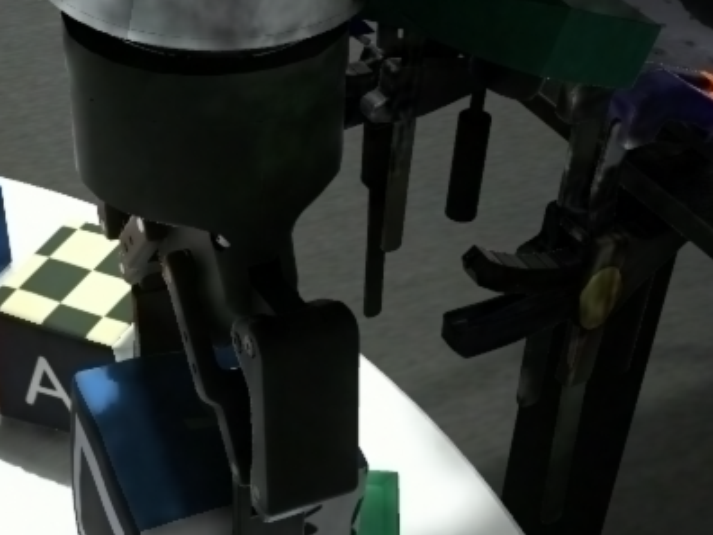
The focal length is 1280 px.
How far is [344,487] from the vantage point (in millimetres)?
345

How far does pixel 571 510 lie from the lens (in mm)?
1044

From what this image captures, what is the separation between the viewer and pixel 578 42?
0.317 meters

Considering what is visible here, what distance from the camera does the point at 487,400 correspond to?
1.761 meters

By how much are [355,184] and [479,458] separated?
0.655m

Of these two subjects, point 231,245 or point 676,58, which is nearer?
point 231,245

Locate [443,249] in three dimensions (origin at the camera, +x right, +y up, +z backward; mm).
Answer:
(139, 29, -2038)

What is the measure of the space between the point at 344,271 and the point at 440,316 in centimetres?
17.4

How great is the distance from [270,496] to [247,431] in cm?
2.7

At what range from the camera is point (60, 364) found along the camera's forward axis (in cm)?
58.4

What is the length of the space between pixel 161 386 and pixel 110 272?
0.189 meters

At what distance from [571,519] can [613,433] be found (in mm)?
93

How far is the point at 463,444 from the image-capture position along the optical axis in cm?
169.1

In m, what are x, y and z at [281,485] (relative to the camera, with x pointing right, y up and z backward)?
(-0.020, -0.057, -0.334)

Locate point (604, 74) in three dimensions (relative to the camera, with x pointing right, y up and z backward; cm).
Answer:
(6.3, 4.9, -32.9)

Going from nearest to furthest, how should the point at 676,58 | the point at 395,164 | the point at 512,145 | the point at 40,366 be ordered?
the point at 40,366
the point at 676,58
the point at 395,164
the point at 512,145

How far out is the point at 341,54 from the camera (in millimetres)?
326

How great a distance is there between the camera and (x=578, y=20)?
31.3 centimetres

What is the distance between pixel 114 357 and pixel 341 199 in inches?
62.00

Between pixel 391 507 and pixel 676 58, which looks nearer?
pixel 391 507

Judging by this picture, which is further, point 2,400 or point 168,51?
point 2,400

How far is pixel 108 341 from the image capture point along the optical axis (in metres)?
0.565

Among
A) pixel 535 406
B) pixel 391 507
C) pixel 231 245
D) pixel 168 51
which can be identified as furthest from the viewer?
pixel 535 406
